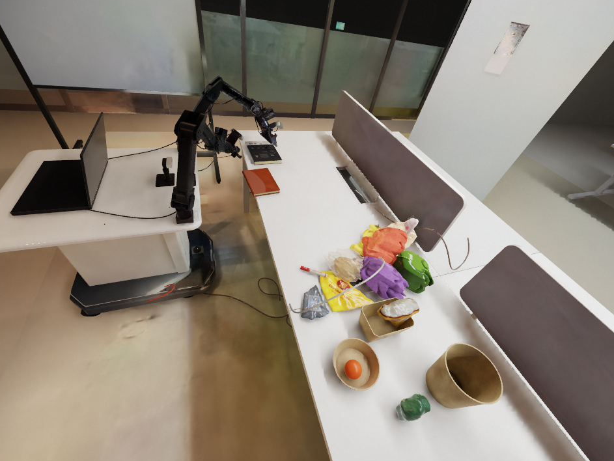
**Question:** Which is closer to the camera if you compare the red book located at column 256, row 182 and the tall tub located at column 469, row 384?
A) the red book
B) the tall tub
**Answer:** B)

**Question:** Depth of the laptop located at column 48, row 188 from the viewer?
A) 111.0cm
B) 418.7cm
C) 215.5cm
D) 813.3cm
**Answer:** A)

**Question:** Estimate the real-world distance between the red book located at column 256, row 182 and point column 547, row 277.
A) 192.6cm
B) 122.6cm
**Answer:** B)

**Question:** Need to know if the clear packet located at column 338, row 261 is further from the camera than point column 245, row 361.
A) No
B) Yes
**Answer:** A)

**Question:** Is the camera more than 60cm away from point column 172, row 346?
A) Yes
B) No
**Answer:** A)

**Question:** distance camera point column 488, row 349
A) 93.1cm
B) 50.1cm
**Answer:** A)

**Question:** Depth comparison between point column 89, row 241 and point column 529, row 264: which is farther?
A) point column 529, row 264
B) point column 89, row 241
**Answer:** B)

